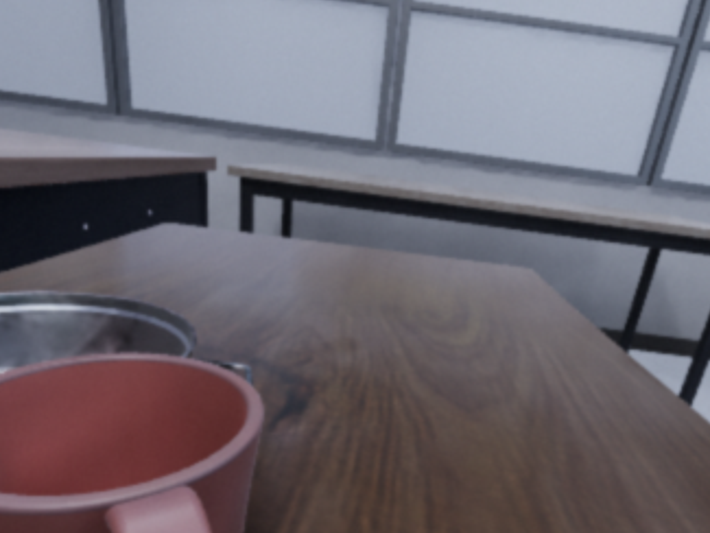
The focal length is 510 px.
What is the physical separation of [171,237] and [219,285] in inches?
6.70

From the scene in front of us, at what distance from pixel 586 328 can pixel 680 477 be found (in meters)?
0.187

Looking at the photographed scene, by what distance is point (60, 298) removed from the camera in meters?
0.208

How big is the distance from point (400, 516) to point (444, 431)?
56mm

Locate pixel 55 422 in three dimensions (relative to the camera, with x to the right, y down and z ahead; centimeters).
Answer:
(-6.8, 3.9, 11.8)

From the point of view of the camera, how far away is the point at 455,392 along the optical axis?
22.0 centimetres

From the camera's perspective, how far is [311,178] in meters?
1.758

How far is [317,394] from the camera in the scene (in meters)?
0.206

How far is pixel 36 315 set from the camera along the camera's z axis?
205 millimetres

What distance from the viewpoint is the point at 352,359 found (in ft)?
0.812

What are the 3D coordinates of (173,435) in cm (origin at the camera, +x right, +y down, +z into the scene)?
(-4.5, 4.6, 12.7)

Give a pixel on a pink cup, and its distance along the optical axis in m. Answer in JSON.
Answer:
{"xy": [121, 457], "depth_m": 0.127}

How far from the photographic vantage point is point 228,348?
24.7 cm

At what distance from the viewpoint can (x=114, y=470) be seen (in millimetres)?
126
